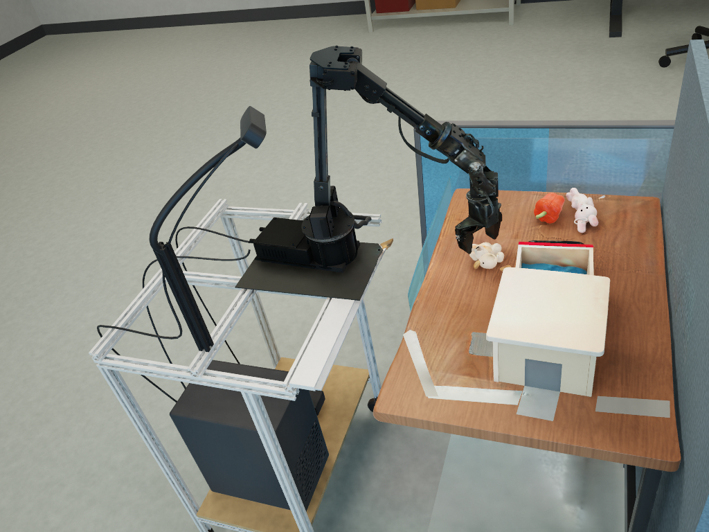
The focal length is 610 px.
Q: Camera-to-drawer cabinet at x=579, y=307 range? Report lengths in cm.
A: 84.1 centimeters
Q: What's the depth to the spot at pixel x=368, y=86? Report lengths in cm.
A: 93.5 centimeters
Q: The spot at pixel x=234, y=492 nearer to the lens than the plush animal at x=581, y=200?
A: no
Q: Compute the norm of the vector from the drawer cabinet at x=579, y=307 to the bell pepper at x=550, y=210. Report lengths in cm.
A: 34.8 centimeters
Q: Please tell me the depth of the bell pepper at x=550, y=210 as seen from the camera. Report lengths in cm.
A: 114.4 centimeters
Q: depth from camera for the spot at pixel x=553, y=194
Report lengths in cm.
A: 117.3 centimeters
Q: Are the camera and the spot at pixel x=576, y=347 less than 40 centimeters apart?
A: no
